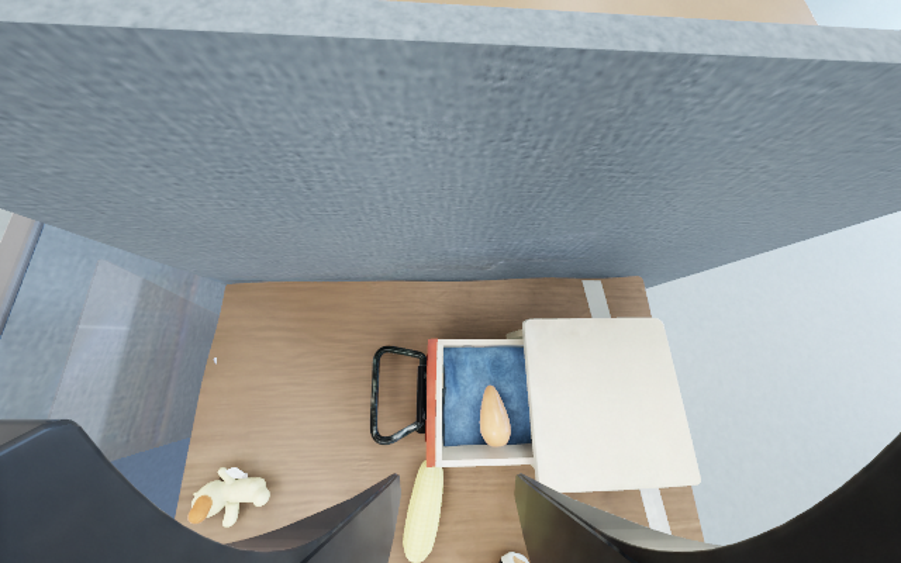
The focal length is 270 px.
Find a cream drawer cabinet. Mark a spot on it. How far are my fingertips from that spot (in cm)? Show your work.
Where the fingertips would meet: pixel (457, 483), depth ≈ 10.7 cm
Cream drawer cabinet: pixel (615, 421), depth ≈ 25.2 cm
Forward = object depth - fingertip depth = 25.2 - 10.7 = 14.5 cm
Right of the fingertips ≈ 15.2 cm
Down from the fingertips ≈ 5.0 cm
Total distance = sqrt(forward^2 + right^2 + down^2) = sqrt(14.5^2 + 15.2^2 + 5.0^2) = 21.6 cm
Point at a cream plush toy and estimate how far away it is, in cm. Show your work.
Pixel: (217, 500)
Edges: (214, 481), (237, 517)
Size in pixels = sqrt((237 - 214)^2 + (517 - 481)^2) = 43 px
Physical size ≈ 4.6 cm
Distance from the camera = focal length * physical size / size in pixels = 270 * 4.6 / 43 = 28.9 cm
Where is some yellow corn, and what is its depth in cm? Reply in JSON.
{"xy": [424, 490], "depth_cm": 28.8}
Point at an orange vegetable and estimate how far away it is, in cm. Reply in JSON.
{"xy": [490, 410], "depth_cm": 27.2}
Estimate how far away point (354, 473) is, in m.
0.32
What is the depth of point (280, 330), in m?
0.35
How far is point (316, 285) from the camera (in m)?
0.37
